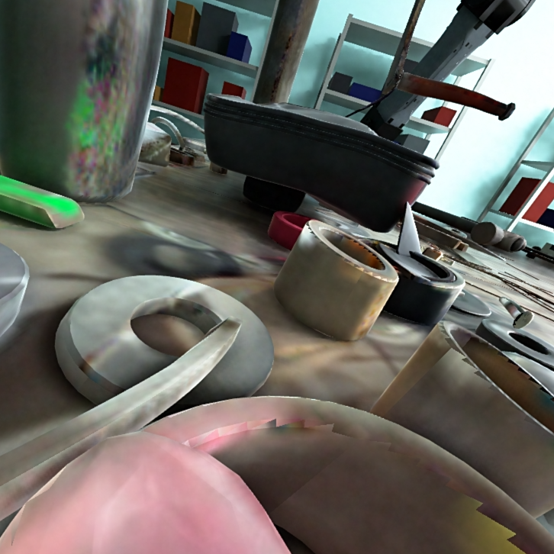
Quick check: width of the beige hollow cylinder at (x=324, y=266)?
3.3 centimeters

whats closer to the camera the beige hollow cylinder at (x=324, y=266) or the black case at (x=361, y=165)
the beige hollow cylinder

